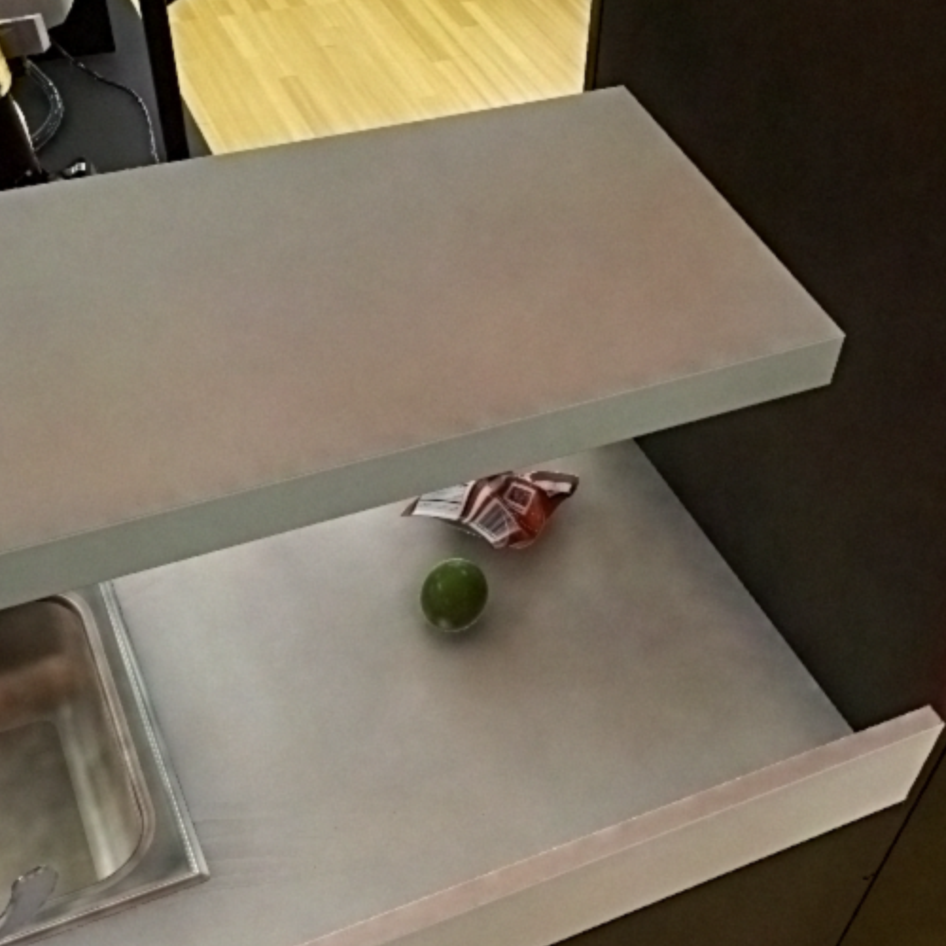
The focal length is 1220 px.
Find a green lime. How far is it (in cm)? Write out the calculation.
Pixel: (455, 598)
Endpoints: (454, 558), (454, 631)
Size in pixels = 631 - 558 = 73 px
Real size ~ 6.3 cm
Distance = focal length * real size / size in pixels = 1220 * 6.3 / 73 = 105.3 cm
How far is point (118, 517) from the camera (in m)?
0.423
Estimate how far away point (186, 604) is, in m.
1.054
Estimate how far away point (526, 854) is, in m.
0.917
